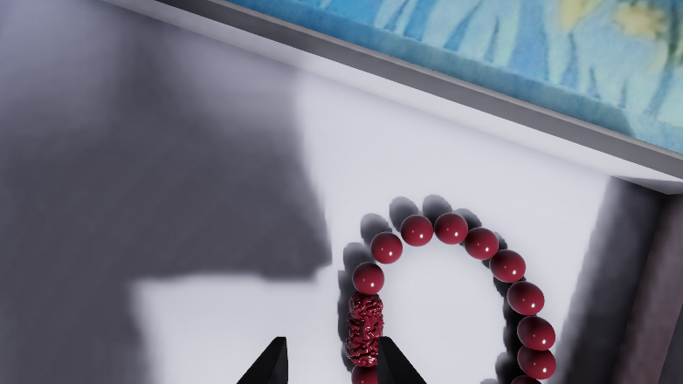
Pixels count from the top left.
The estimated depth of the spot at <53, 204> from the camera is fourteen centimetres.
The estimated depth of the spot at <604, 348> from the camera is fourteen centimetres.
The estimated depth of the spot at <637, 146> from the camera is eleven centimetres.
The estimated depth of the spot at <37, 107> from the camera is fourteen centimetres.
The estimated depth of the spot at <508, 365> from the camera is thirteen centimetres.
